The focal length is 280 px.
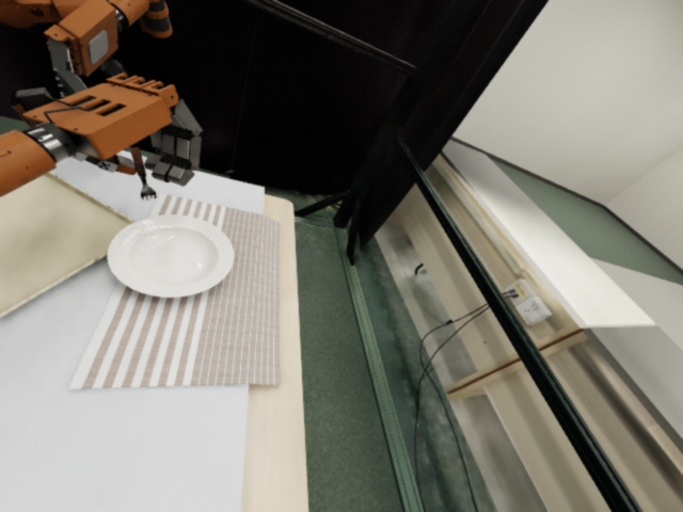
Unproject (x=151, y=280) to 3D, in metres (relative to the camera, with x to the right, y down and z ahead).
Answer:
(-0.354, 0.045, 0.512)

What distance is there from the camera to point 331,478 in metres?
0.99

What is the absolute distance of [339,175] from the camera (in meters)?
2.09

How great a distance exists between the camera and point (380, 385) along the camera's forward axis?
4.213ft

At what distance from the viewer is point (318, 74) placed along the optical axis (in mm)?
1495

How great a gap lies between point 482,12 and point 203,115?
147.3cm

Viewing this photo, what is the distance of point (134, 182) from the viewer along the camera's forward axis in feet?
2.19

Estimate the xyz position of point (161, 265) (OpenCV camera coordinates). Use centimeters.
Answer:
(-35.6, 1.8, 54.5)

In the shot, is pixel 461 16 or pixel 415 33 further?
pixel 415 33

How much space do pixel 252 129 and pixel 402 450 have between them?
5.959 ft

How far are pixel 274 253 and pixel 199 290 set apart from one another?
0.762 feet

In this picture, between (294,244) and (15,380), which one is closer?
(15,380)

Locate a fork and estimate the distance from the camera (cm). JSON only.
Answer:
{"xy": [138, 162], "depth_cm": 53.1}

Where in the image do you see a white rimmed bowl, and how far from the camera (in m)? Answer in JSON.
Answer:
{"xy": [165, 265], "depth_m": 0.548}

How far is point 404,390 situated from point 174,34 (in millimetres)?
2026

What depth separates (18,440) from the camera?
33.6 cm

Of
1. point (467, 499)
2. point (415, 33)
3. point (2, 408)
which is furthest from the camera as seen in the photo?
point (415, 33)

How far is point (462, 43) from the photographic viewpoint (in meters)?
1.28

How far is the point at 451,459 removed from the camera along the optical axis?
121.5 centimetres
